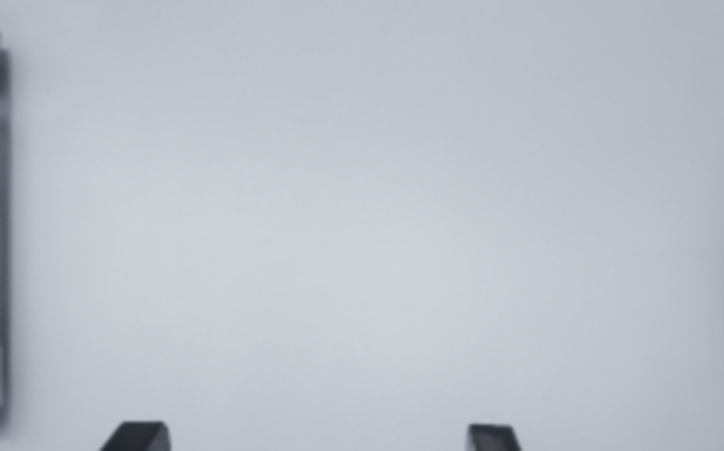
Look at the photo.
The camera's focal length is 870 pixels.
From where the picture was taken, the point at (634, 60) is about 26 centimeters away.
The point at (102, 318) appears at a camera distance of 24 centimeters.
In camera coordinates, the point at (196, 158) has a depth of 26 centimeters.
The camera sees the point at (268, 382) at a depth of 23 centimeters.
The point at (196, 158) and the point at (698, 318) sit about 15 centimeters from each other.
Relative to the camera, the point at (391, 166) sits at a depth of 25 centimeters.
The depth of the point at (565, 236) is 24 centimeters.
